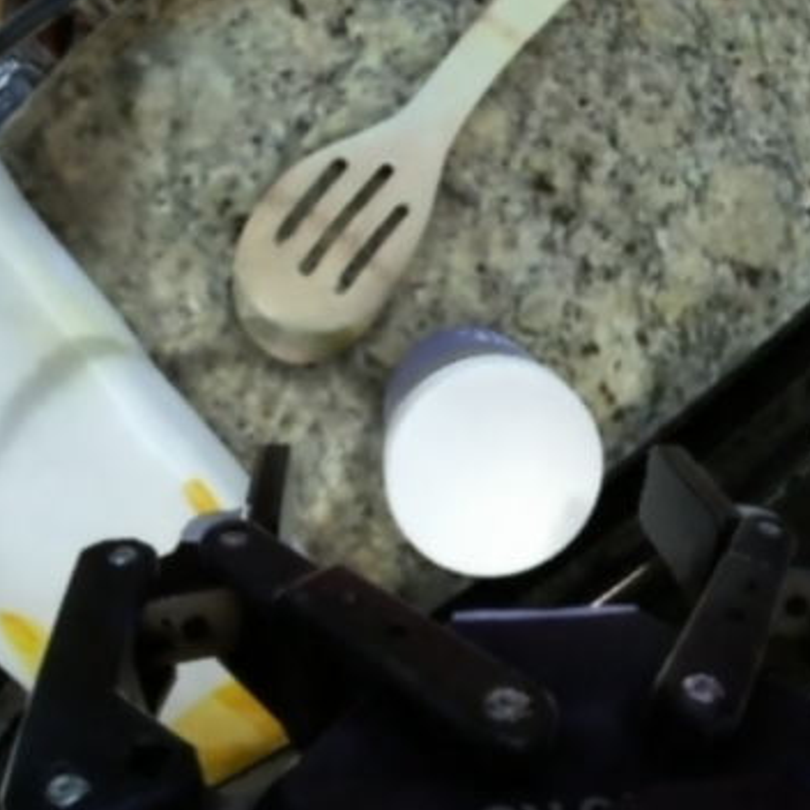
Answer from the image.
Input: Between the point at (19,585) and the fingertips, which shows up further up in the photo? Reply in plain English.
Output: In the photo, the fingertips appear further up.
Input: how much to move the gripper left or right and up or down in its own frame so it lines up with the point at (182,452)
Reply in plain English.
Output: The gripper should go 0.086 m left and 0.024 m down.
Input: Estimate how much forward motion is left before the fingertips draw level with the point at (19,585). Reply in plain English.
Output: The point at (19,585): 0.035 m.
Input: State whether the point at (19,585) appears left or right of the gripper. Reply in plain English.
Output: Pretty sure it's left.
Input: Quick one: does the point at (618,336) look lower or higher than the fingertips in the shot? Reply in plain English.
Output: The point at (618,336) is higher in the shot.
